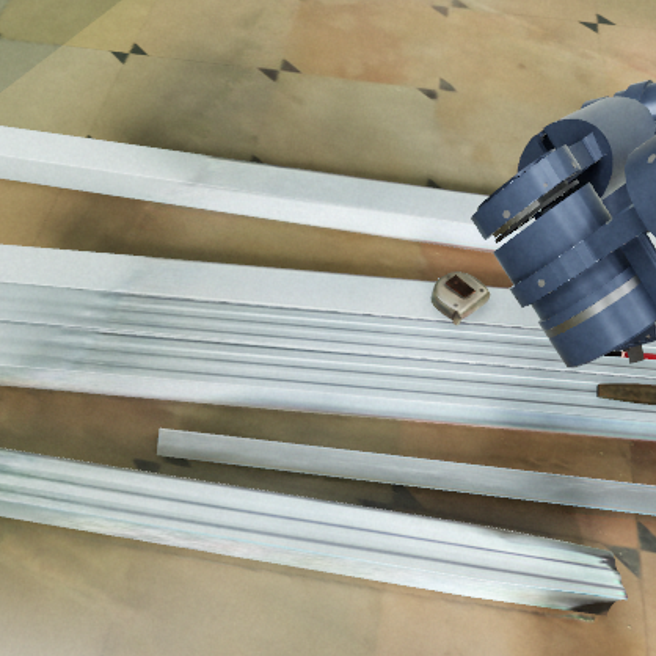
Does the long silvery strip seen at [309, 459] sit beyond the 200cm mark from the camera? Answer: No.
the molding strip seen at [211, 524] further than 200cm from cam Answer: No.
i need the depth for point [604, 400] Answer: Around 95.1cm.
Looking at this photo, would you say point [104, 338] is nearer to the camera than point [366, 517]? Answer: No.
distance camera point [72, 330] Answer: Around 95.2cm.
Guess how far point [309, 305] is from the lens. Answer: Around 102.2cm.
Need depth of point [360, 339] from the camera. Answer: Around 98.7cm.
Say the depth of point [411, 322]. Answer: Around 101.7cm.
